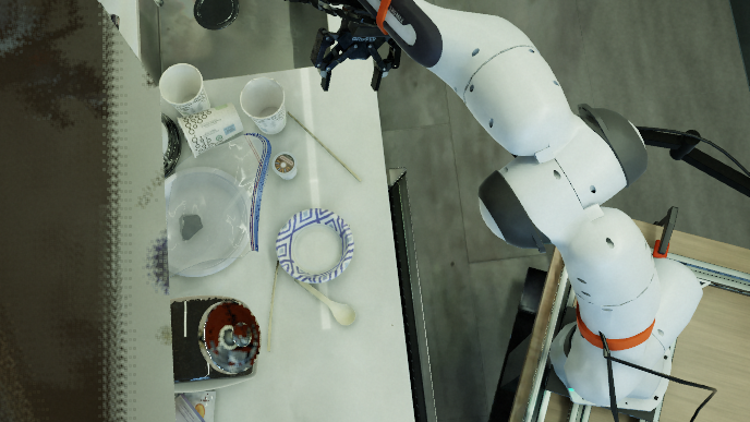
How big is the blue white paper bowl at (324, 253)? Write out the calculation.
Physical span ≈ 15.0 cm
Edge pixels: (287, 273), (342, 218)
Span in pixels = sqrt((342 - 287)^2 + (273 - 218)^2) = 78 px
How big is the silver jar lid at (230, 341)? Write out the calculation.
Physical span ≈ 12.9 cm
Edge pixels: (230, 300), (230, 374)
Span in pixels = 374 - 300 = 74 px
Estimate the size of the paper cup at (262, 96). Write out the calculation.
Physical span ≈ 10.9 cm
Edge pixels: (262, 77), (262, 130)
Span in pixels = 130 - 77 = 53 px
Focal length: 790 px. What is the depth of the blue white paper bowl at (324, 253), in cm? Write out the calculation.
Depth = focal length * physical span / span in pixels = 790 * 15.0 / 78 = 151.9 cm
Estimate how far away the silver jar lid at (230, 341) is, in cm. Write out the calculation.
Depth = focal length * physical span / span in pixels = 790 * 12.9 / 74 = 137.7 cm
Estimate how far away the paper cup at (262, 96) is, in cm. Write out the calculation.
Depth = focal length * physical span / span in pixels = 790 * 10.9 / 53 = 162.5 cm
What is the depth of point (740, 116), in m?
2.434
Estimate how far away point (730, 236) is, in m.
2.356
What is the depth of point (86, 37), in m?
0.767
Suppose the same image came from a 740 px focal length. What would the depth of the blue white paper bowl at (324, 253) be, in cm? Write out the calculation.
Depth = focal length * physical span / span in pixels = 740 * 15.0 / 78 = 142.3 cm
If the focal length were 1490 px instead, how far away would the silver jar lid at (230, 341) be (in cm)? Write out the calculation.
Depth = focal length * physical span / span in pixels = 1490 * 12.9 / 74 = 259.7 cm
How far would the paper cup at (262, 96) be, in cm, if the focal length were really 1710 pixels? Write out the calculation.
Depth = focal length * physical span / span in pixels = 1710 * 10.9 / 53 = 351.7 cm
